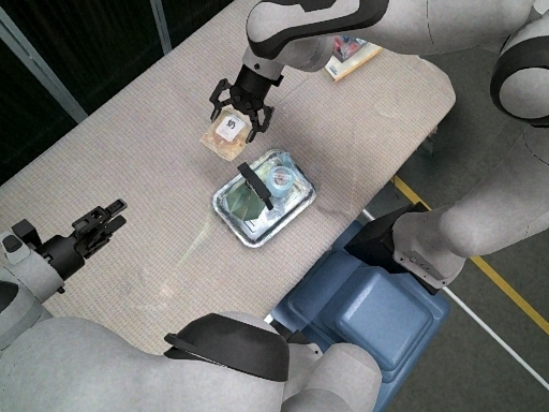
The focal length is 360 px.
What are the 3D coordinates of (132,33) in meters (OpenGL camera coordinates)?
(-0.550, 0.666, -1.410)

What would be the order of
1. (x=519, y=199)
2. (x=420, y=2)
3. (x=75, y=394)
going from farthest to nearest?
(x=519, y=199) > (x=420, y=2) > (x=75, y=394)

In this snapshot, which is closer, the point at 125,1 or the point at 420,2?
the point at 420,2

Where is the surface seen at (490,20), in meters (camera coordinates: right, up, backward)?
(0.267, 0.229, -0.451)

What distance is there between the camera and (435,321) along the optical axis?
1.358 meters

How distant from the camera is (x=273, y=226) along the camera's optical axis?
38.76 inches

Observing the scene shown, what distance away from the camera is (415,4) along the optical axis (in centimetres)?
49.1

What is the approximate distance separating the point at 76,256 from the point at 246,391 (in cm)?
48.1

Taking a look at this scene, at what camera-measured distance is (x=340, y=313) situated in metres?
0.949

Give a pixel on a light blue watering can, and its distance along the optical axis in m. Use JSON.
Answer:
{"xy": [280, 181], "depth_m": 0.922}

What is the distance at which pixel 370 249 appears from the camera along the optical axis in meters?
1.159

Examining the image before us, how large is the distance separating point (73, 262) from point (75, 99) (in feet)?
3.170

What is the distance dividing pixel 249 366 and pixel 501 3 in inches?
19.38

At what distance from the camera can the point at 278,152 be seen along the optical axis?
1.020 m

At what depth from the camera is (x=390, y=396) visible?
128.7cm

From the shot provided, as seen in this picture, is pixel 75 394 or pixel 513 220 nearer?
pixel 75 394

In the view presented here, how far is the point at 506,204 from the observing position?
60.5 centimetres

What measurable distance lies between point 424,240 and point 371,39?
533 mm
